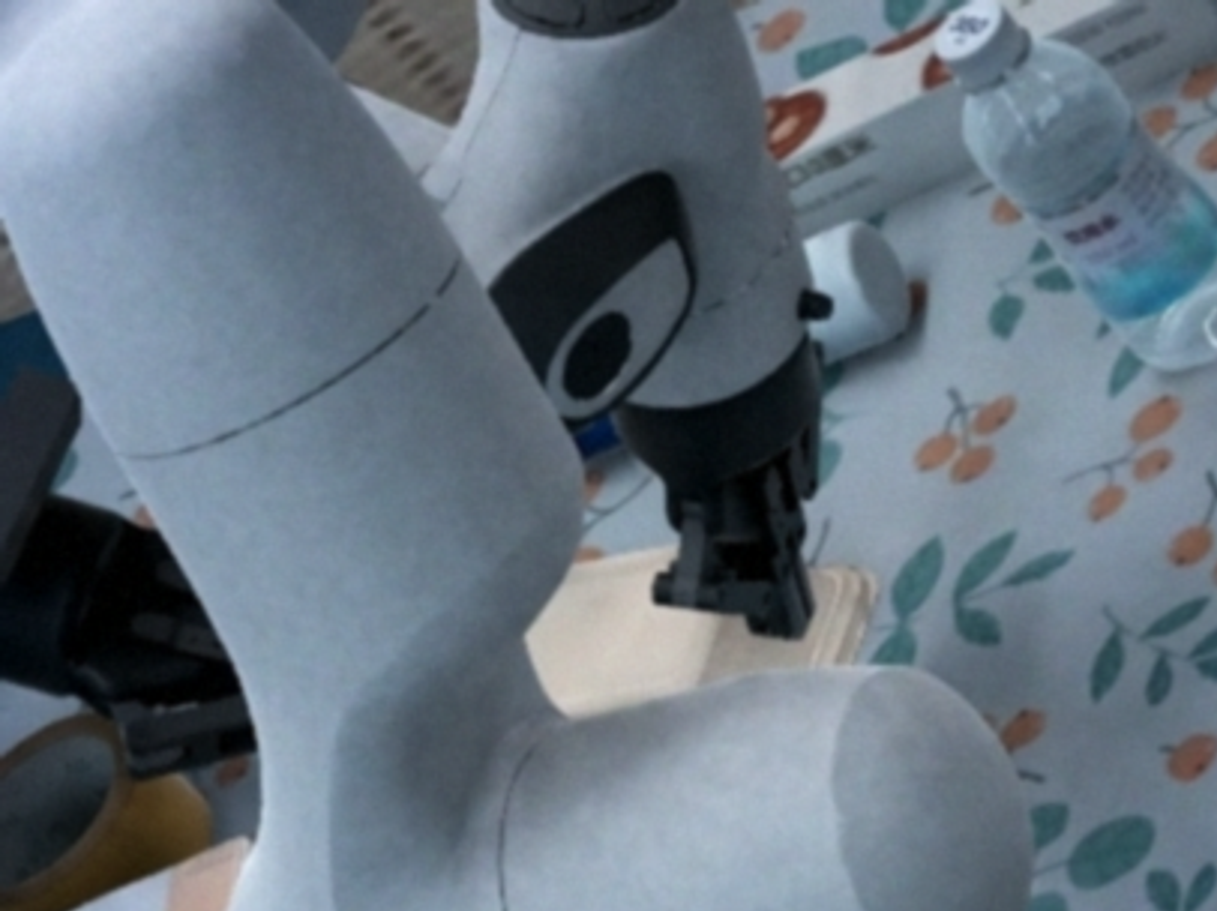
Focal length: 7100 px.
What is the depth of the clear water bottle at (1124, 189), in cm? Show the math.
Physical size ≈ 5.5 cm
Endpoints: (1052, 249), (1168, 154)
Apparent size = √((1168 − 1052)² + (249 − 154)²) = 150 px
Distance = focal length × physical size ÷ apparent size = 7100 × 5.5 ÷ 150 = 260.3 cm
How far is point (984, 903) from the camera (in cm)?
193.9
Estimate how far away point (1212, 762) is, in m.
2.481
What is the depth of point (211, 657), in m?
2.699
